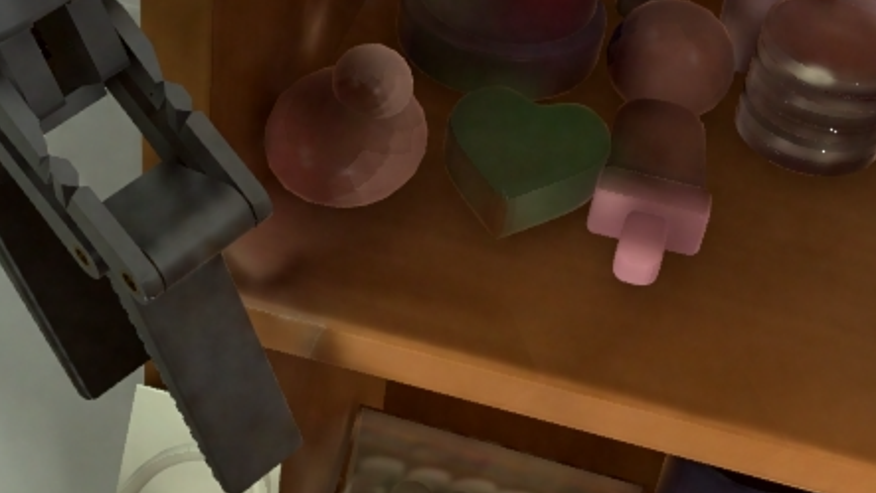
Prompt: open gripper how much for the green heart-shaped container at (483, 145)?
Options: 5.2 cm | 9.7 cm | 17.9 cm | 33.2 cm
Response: 5.2 cm

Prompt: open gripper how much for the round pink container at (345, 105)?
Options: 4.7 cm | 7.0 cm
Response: 4.7 cm

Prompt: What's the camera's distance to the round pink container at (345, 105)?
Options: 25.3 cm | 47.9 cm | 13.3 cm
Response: 47.9 cm

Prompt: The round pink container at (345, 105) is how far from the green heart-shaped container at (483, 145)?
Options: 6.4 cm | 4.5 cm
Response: 4.5 cm

